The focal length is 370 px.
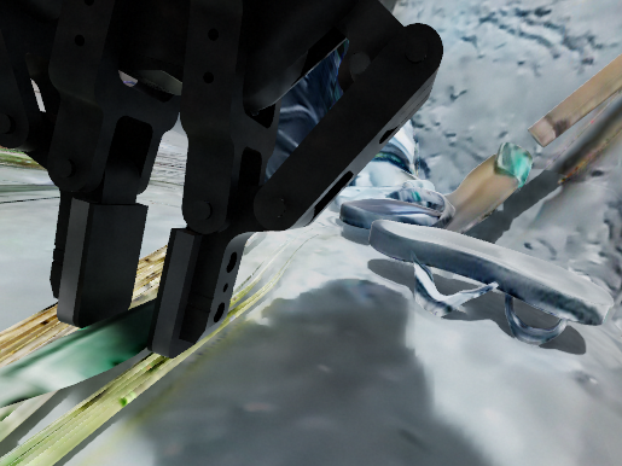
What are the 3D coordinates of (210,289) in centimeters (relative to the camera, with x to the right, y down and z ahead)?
(-2.6, 1.7, 10.5)

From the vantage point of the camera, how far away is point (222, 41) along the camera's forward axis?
0.090 meters

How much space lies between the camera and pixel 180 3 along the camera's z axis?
9.9 centimetres

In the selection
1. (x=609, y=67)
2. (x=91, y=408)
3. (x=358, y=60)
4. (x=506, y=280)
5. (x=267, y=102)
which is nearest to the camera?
(x=358, y=60)

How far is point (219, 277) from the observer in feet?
0.345

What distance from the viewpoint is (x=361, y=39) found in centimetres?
9.5

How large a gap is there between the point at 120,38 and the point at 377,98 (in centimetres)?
6.3

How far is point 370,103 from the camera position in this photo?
0.289 feet

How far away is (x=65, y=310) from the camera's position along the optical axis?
4.37 inches

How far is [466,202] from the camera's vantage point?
48.2 cm

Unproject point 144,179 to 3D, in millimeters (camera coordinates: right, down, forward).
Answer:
(-50, -15, 126)

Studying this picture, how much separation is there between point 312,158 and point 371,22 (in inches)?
1.42

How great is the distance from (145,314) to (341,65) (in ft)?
0.305

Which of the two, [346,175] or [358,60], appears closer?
[358,60]

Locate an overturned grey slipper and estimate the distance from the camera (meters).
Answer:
(568,293), 0.285 meters

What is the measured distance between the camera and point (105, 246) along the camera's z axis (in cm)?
11.4

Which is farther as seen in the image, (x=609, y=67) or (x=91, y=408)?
(x=609, y=67)

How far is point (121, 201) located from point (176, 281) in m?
0.033
